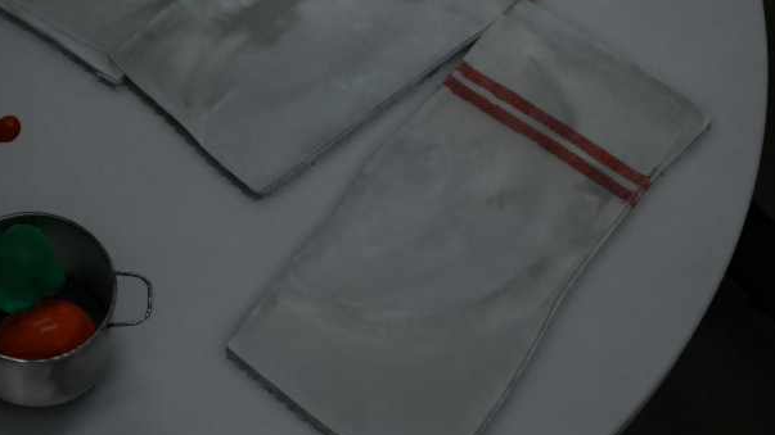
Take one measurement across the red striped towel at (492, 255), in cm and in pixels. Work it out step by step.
Real size ≈ 14.7 cm
Edge pixels: (367, 163), (561, 305)
Size in the image = sqrt((561 - 367)^2 + (305 - 163)^2) = 240 px
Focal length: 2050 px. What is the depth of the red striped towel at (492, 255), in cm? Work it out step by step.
Distance = focal length * real size / size in the image = 2050 * 14.7 / 240 = 125.6 cm
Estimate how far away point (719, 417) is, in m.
1.98
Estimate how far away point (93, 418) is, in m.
1.16
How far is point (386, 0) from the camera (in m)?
1.32
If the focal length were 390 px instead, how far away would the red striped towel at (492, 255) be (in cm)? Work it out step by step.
Distance = focal length * real size / size in the image = 390 * 14.7 / 240 = 23.9 cm
